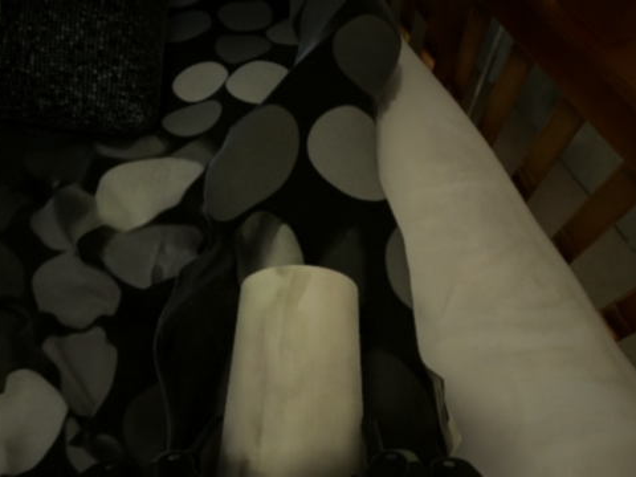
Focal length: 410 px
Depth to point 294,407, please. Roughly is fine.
About 6 inches
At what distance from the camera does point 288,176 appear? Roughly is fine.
About 14 inches
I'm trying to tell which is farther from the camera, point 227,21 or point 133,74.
Point 227,21
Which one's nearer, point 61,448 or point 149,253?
Point 61,448
